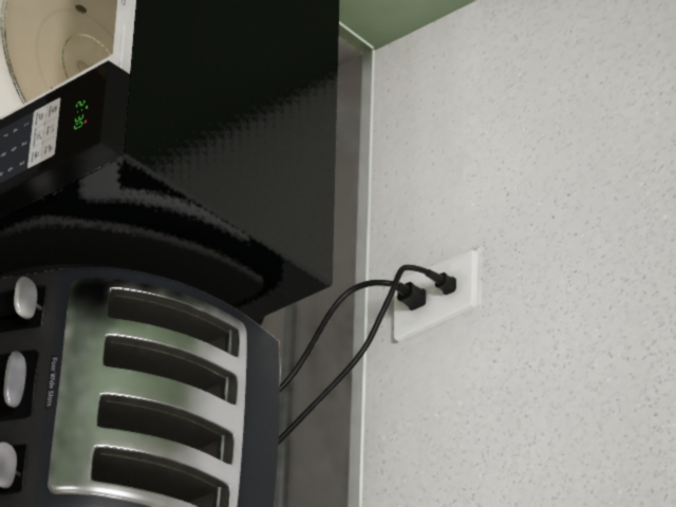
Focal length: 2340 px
Query: Is it pixel column 196, row 168 or pixel column 369, row 168 that's farther from the camera? Reply in plain English.
Result: Looking at pixel column 196, row 168 and pixel column 369, row 168, the one further back is pixel column 369, row 168.
Query: Could you estimate how far pixel column 372, row 132 is from the camera? I need it in metres. A rough figure will do. Reply in plain English.
Result: The depth of pixel column 372, row 132 is 2.8 metres.
Query: Ranking pixel column 225, row 331 and pixel column 579, row 26 by distance from the camera, which comes out farther? Reply in plain English.
Result: Of the pair pixel column 225, row 331 and pixel column 579, row 26, the one farther out is pixel column 579, row 26.
Query: What is the depth value of pixel column 671, row 351? I need it in metres. A rough figure will do. Reply in plain English.
Result: The distance from the camera to pixel column 671, row 351 is 2.3 metres.
Query: From this vantage point, how far off is pixel column 99, row 455? I need it in metres. A rough figure will do. Reply in plain English.
Result: From the viewpoint of this photo, pixel column 99, row 455 is 2.1 metres away.
